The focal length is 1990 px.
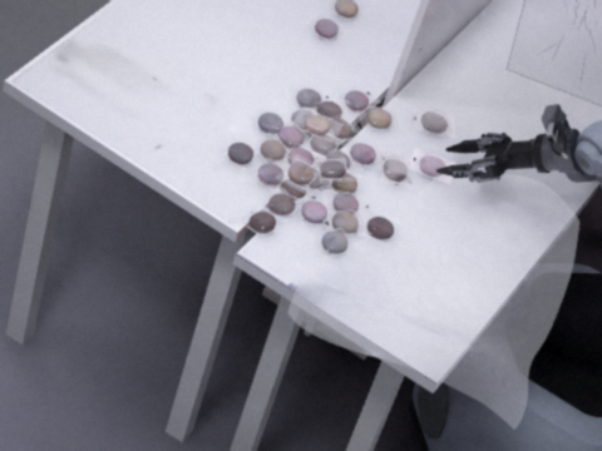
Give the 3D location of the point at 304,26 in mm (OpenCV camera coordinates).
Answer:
(6, -372, 3737)

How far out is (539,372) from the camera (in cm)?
381.7

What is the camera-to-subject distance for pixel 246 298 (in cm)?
419.2

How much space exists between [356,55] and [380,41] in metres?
0.07

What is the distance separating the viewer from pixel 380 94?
3661 mm

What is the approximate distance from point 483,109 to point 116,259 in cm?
91.5

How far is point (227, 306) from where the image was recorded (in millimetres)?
3635

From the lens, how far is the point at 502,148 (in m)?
3.48

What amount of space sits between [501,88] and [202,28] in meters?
0.58

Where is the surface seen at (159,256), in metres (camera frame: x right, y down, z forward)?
(-0.298, 0.065, 4.219)

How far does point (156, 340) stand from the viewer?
405.8 centimetres

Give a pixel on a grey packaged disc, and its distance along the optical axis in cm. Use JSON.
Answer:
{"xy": [393, 171], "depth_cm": 350.4}

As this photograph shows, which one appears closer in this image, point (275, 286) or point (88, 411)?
point (275, 286)

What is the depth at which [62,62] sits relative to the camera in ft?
11.53

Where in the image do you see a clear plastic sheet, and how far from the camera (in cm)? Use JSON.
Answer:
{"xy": [488, 321], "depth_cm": 332.1}

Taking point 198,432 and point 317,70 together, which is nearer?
point 317,70

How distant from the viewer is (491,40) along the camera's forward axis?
385.2cm

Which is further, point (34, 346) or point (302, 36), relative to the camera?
point (34, 346)

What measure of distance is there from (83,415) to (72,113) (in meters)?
0.72
